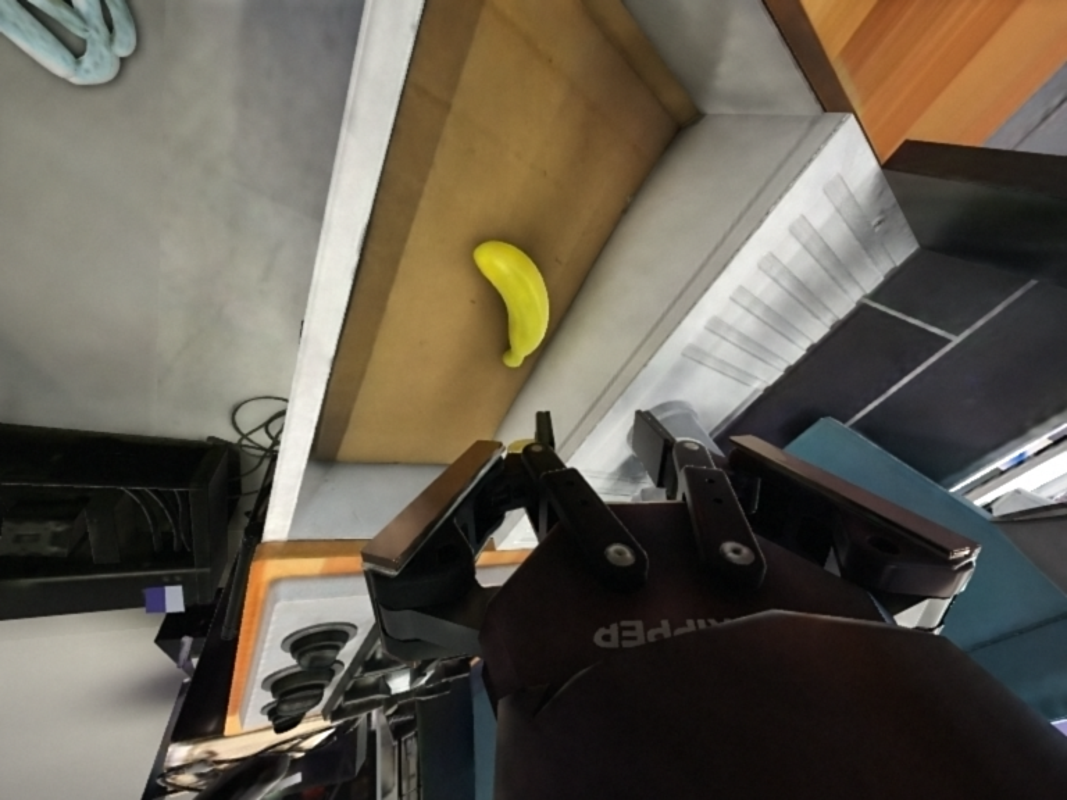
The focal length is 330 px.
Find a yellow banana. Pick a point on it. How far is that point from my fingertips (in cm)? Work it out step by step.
Where the fingertips would meet: at (592, 424), depth ≈ 17.1 cm
Yellow banana: at (499, 261), depth ≈ 19.4 cm
Forward = object depth − fingertip depth = 19.4 − 17.1 = 2.3 cm
Right of the fingertips ≈ -4.9 cm
Down from the fingertips ≈ -9.3 cm
Total distance = √(forward² + right² + down²) = √(2.3² + (-4.9)² + (-9.3)²) = 10.8 cm
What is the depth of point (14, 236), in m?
0.471
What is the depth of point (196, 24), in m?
0.404
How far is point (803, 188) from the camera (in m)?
0.145
